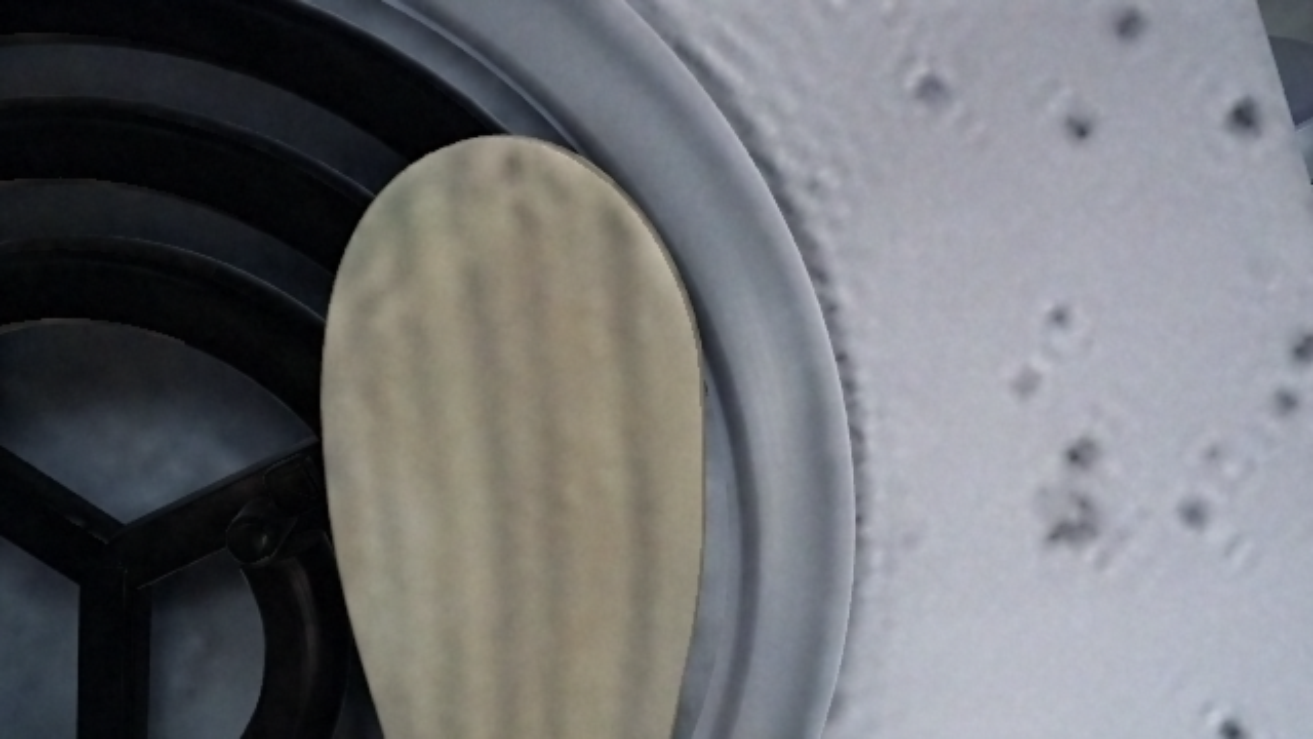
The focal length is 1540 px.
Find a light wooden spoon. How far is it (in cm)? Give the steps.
Location: (559, 337)
Endpoints: (322, 437), (705, 437)
Size in pixels = 705 − 322 = 383 px
Actual size ≈ 3.1 cm
Depth = focal length × actual size / size in pixels = 1540 × 3.1 / 383 = 12.5 cm
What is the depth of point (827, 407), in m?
0.137
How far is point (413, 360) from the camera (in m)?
0.123
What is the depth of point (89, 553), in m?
0.135
